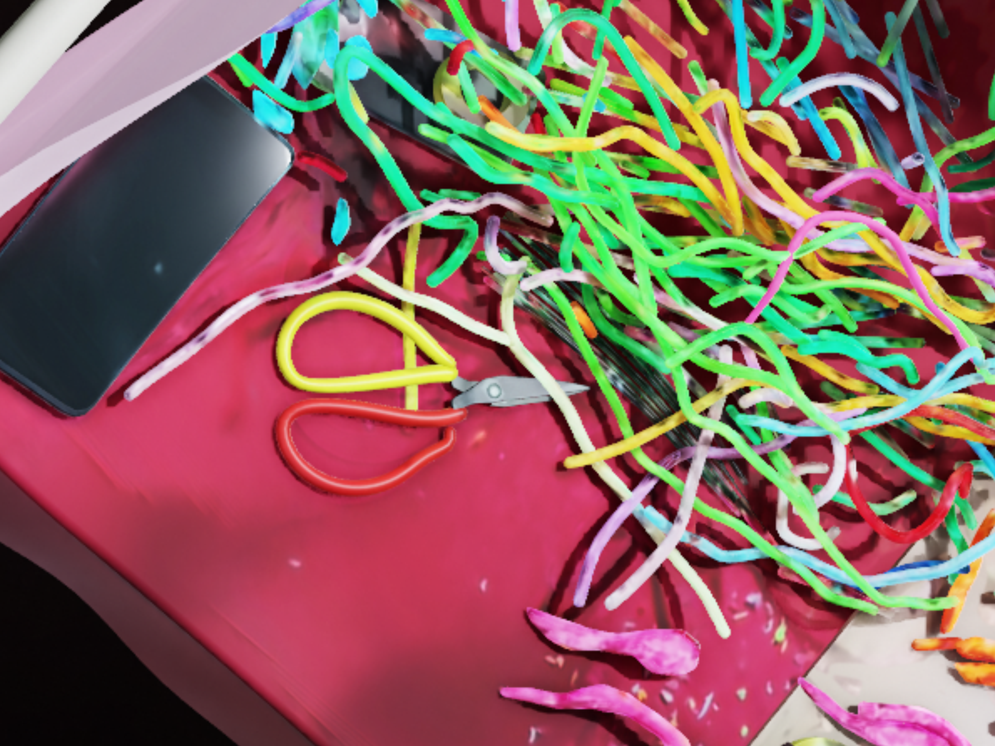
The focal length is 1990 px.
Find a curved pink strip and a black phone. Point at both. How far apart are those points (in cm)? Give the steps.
Curved pink strip: pixel (933, 721), depth ≈ 106.2 cm
Black phone: pixel (191, 163), depth ≈ 92.4 cm
Difference in the image plane ≈ 46.5 cm
Depth difference = 106.2 - 92.4 = 13.8 cm
Distance = √(difference in the image plane² + depth difference²) = √(46.5² + 13.8²) = 48.5 cm
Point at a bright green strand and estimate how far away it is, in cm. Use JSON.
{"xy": [668, 260], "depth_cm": 98.9}
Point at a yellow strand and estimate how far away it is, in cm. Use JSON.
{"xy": [571, 144], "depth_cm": 94.5}
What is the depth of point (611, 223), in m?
0.97
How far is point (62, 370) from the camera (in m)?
0.89
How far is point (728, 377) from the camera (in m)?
1.02
